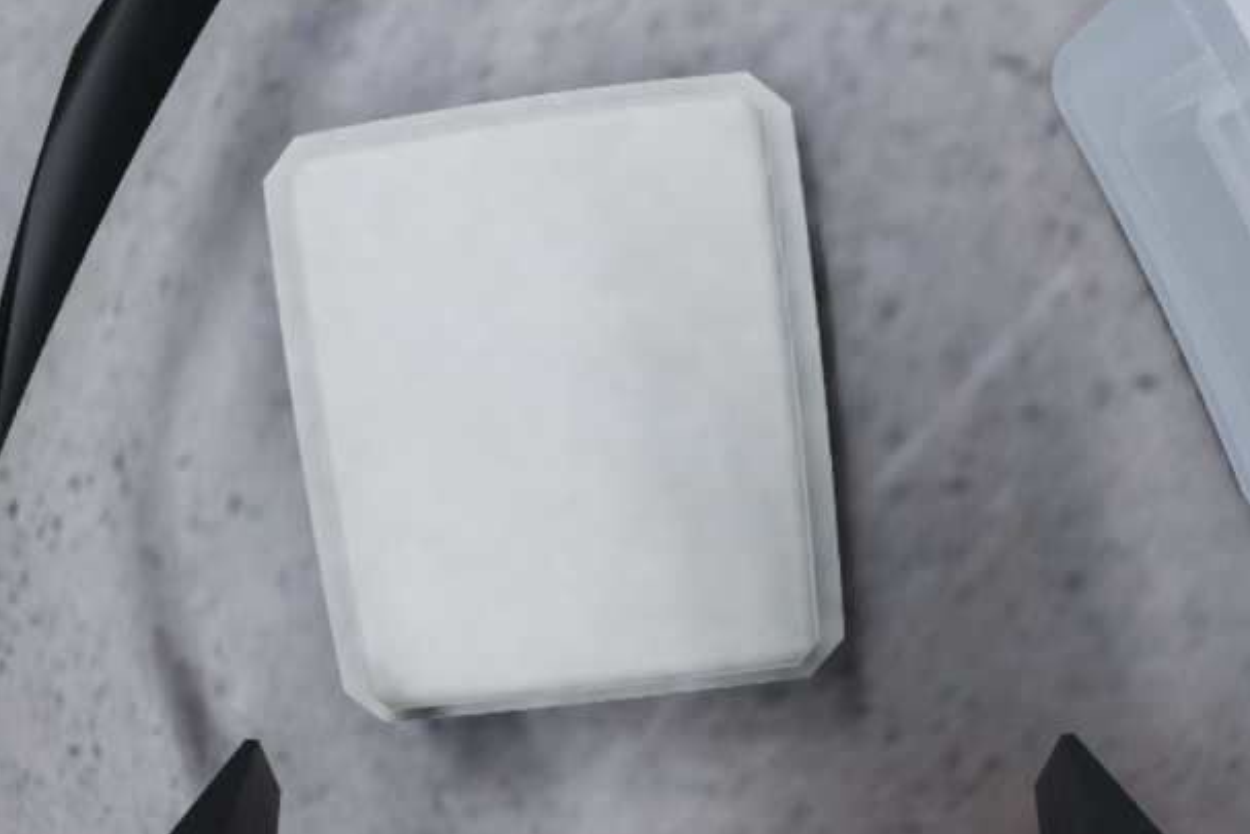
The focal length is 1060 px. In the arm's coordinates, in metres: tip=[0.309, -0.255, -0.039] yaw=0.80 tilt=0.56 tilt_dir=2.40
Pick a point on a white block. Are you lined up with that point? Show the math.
White block: at (633, 301)
Where the gripper would land: (658, 688)
Gap right in the picture ≈ -0.004 m
Gap up in the picture ≈ 0.050 m
Picture right, in the arm's axes = (cos(yaw), sin(yaw)) = (cos(0.80), sin(0.80)) = (0.697, 0.717)
Picture up, in the arm's axes = (-sin(yaw), cos(yaw)) = (-0.717, 0.697)
Move = gap right × picture right + gap up × picture up = -0.004 × (0.697, 0.717) + 0.050 × (-0.717, 0.697) = (-0.039, 0.032) m
Goal = tip + move = (0.309, -0.255) + (-0.039, 0.032) = (0.270, -0.223) m
Length of the move = √((-0.039)² + 0.032²) = 0.050 m
Lined up (within 0.02 m)? 0.050 ≥ 0.02, so no
